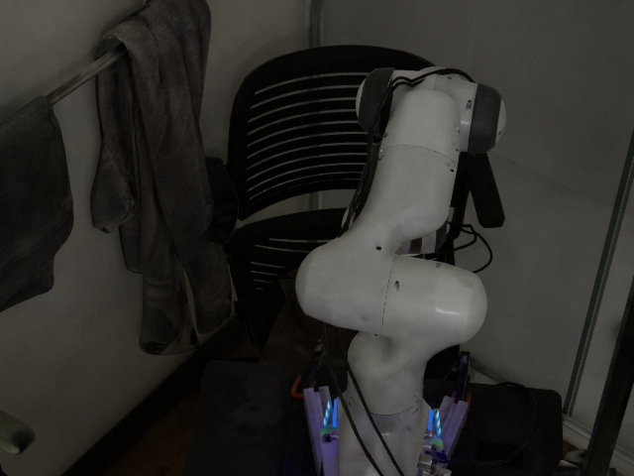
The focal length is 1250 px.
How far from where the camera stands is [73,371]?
99.70 inches

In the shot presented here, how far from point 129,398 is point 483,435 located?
1.031 metres

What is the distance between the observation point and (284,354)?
7.845ft

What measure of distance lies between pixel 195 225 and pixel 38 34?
52.9cm

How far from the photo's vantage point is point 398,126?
5.570 ft

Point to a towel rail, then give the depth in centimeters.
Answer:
[97,67], 203.5 centimeters

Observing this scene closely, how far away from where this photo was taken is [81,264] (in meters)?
2.383

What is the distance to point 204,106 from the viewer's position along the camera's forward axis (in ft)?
8.126

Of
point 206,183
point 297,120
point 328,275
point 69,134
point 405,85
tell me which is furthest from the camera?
point 297,120

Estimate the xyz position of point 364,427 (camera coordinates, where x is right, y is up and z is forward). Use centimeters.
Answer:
(6.7, -27.1, 178.1)

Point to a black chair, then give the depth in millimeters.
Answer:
(227, 178), 2428 millimeters

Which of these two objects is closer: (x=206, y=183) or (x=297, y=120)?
(x=206, y=183)

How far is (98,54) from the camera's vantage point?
82.86 inches

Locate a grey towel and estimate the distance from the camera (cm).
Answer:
(172, 39), 209.7 cm

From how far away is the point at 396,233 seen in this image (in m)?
1.660

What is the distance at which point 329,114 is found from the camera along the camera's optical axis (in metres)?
2.510

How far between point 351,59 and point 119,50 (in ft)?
1.821

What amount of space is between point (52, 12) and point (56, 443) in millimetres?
1005

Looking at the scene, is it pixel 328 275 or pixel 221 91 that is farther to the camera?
pixel 221 91

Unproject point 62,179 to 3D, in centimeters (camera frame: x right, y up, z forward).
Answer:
(-41.9, 9.5, 205.6)
